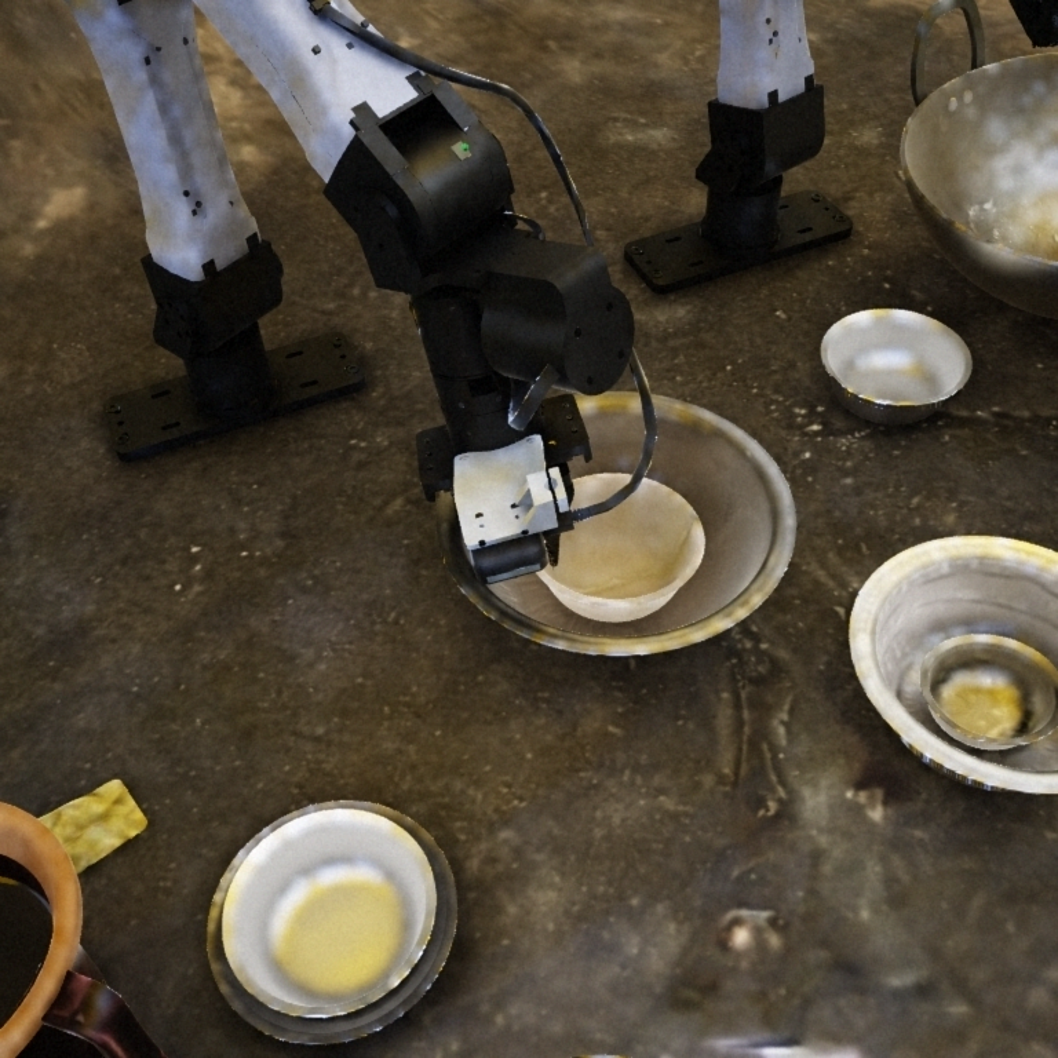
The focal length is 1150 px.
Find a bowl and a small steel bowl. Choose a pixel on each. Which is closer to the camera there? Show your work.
Bowl: at (909, 367), depth ≈ 90.3 cm
Small steel bowl: at (963, 679), depth ≈ 70.9 cm
Comparison: 70.9 < 90.3
Closer to the camera: small steel bowl
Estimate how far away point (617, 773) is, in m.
0.68
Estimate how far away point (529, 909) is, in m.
0.63
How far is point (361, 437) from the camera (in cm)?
88.2
